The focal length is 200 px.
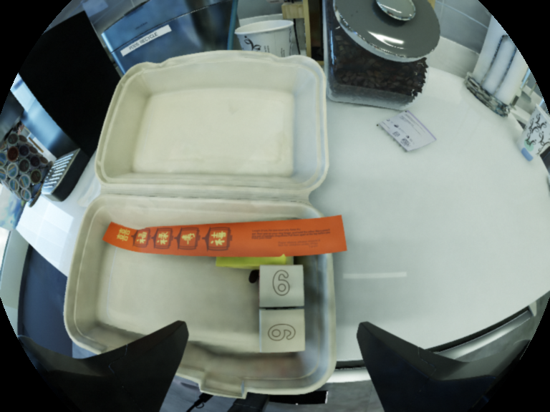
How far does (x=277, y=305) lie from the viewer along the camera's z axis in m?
0.120

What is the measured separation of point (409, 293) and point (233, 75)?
0.950 feet

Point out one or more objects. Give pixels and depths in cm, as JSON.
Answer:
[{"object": "cube", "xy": [272, 327], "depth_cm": 11.2}, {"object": "orange strip", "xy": [184, 242], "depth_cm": 15.3}]

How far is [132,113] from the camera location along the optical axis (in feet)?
0.595

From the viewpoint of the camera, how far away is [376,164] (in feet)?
0.670

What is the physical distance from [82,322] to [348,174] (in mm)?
307

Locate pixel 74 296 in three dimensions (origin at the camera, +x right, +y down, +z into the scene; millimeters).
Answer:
(-180, 81, 100)

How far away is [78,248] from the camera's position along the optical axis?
4.61 inches

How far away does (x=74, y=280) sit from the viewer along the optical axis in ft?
0.345

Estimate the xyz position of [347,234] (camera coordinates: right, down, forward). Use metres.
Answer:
(0.066, 0.026, 0.172)

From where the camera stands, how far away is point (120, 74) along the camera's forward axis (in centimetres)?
43.0

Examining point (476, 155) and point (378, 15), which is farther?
point (476, 155)

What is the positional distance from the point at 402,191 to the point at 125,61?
47.4 centimetres

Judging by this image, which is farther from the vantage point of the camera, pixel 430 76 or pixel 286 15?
pixel 430 76

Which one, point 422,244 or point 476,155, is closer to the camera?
point 422,244

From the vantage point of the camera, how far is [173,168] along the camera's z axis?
196mm

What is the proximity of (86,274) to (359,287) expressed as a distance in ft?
0.819

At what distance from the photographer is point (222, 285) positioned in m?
0.149
